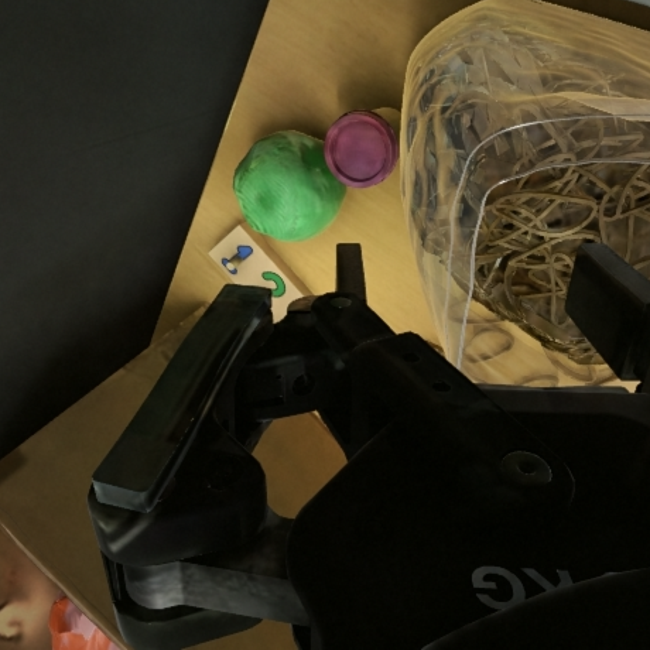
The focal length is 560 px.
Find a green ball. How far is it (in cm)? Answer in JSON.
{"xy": [291, 204], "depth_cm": 38.0}
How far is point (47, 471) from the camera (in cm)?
38.4
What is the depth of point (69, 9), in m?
0.301
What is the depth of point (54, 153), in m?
0.361
